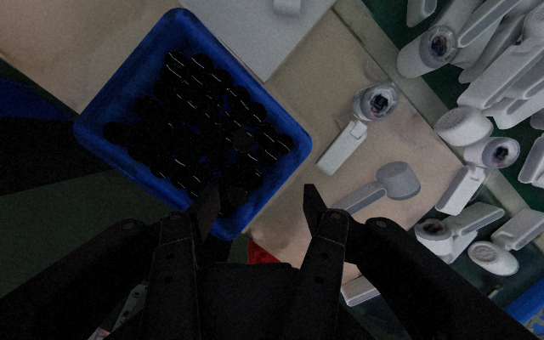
Is the round cover seen at (241, 138) nearer the camera than the surface at (397, 264), or is it the reverse?
The surface at (397, 264)
Along the viewing direction, how far away is the grey handheld fan seen at (391, 175)? Round it.
~30 cm
How far are the grey handheld fan seen at (391, 175) and the white fan seen at (381, 106) from each other? Round it.
~12 cm
Is the surface at (446, 251) farther from the camera than the surface at (225, 65)? (Y/N)
Y
